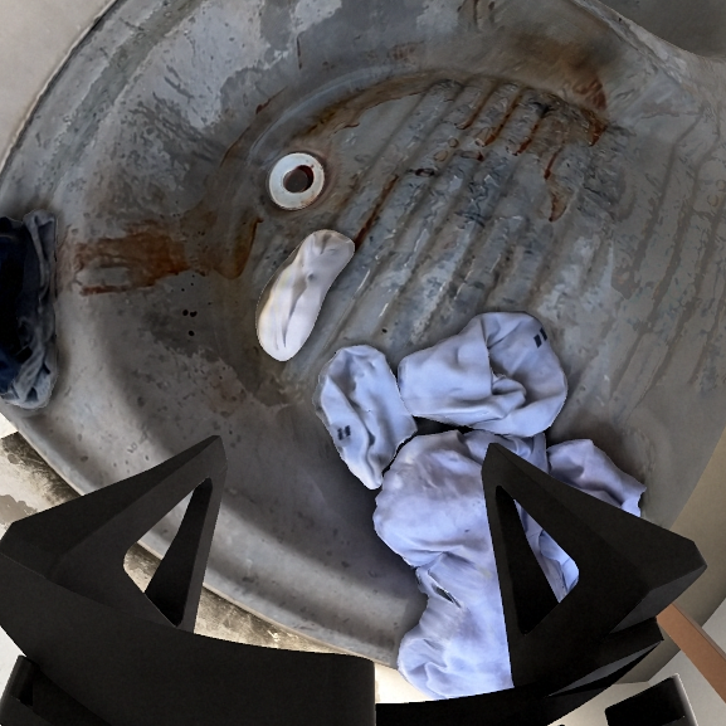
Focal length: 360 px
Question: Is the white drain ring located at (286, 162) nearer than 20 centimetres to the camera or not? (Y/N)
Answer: N

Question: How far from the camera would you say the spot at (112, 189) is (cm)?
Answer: 21.7 centimetres

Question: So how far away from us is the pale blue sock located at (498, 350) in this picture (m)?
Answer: 0.268 metres

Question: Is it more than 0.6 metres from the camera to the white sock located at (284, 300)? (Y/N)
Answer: N

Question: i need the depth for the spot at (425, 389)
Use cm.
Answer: 27.1 centimetres

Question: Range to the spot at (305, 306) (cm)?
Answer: 29.4 centimetres

